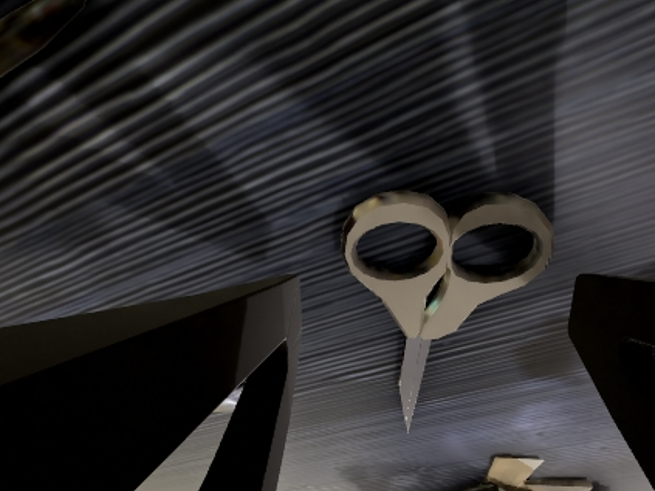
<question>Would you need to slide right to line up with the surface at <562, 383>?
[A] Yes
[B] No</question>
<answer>[A]</answer>
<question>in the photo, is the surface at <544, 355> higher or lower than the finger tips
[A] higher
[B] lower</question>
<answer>[B]</answer>
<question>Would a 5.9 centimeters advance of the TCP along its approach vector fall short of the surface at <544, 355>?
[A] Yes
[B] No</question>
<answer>[B]</answer>
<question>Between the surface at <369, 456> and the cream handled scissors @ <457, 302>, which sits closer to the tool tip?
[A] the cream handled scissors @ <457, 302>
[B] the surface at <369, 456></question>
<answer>[A]</answer>
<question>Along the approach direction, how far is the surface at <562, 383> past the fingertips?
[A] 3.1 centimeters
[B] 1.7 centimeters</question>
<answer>[A]</answer>
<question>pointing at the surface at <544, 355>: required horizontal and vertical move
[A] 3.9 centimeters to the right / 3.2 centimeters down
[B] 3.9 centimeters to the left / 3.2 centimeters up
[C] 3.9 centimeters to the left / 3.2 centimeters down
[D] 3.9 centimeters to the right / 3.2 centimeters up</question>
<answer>[A]</answer>
